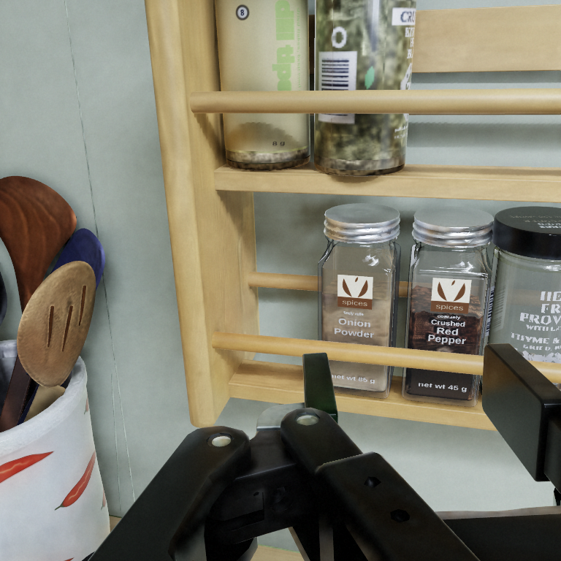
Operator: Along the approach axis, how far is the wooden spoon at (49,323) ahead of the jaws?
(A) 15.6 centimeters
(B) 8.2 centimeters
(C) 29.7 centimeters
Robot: A
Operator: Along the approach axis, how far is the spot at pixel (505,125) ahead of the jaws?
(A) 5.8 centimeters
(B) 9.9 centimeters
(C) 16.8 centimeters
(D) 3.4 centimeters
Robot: C
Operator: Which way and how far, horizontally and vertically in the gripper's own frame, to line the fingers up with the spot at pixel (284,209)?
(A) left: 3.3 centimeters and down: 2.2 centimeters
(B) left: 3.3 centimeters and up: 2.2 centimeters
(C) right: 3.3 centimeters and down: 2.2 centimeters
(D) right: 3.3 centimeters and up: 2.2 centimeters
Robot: B
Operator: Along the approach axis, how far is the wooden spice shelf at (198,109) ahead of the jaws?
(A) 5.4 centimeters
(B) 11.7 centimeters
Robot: B
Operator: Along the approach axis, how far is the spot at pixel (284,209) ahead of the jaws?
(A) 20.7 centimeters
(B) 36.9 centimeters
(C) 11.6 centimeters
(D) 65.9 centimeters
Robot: A
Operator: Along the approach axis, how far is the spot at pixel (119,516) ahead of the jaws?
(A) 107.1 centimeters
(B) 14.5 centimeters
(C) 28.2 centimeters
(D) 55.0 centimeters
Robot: C
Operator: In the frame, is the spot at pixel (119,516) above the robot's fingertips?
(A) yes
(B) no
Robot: B
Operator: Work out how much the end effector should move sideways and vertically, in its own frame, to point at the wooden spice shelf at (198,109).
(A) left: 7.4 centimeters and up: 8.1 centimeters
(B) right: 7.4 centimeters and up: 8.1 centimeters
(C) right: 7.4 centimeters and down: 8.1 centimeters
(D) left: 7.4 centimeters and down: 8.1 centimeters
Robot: A
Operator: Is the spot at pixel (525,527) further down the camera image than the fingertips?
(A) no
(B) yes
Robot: B
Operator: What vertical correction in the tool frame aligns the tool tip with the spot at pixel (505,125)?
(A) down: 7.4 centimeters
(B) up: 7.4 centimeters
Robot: B
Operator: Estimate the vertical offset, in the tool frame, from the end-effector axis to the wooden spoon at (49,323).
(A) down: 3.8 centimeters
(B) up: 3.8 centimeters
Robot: A
